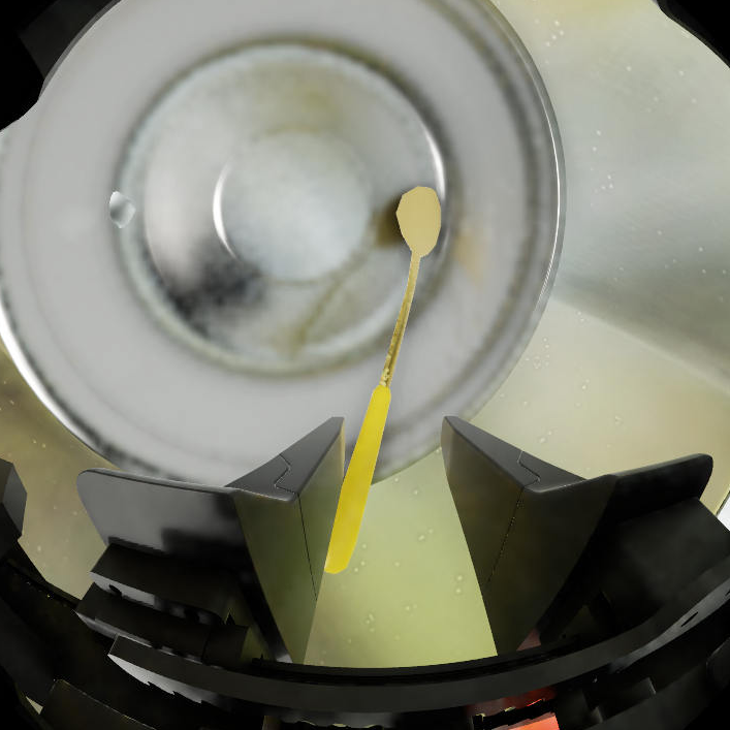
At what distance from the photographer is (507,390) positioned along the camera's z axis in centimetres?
18.1

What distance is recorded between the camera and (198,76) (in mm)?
96

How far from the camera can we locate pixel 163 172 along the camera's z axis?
0.111 m

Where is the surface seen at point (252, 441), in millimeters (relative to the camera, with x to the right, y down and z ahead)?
(-48, 33, 135)

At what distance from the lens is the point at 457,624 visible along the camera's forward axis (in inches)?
4.24

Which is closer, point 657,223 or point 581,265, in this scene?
point 657,223

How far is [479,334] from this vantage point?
0.566 ft

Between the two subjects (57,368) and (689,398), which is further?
(689,398)

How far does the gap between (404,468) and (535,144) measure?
6.80 inches

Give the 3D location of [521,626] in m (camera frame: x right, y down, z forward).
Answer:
(0.032, 0.052, 0.048)

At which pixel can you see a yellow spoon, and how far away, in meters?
[422,203], 0.172 meters

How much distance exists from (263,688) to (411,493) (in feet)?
0.509

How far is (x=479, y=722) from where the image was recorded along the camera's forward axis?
0.092 ft

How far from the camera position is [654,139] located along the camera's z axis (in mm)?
77

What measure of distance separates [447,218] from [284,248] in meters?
0.099

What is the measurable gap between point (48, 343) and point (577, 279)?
263 mm

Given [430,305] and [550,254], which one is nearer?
[550,254]

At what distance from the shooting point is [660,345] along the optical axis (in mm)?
139
